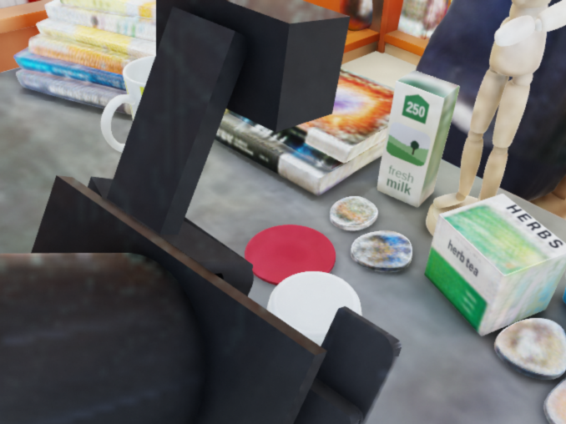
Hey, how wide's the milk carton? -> 6.4 centimetres.
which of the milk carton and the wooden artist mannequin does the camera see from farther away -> The milk carton.
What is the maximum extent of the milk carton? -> 13.4 centimetres.
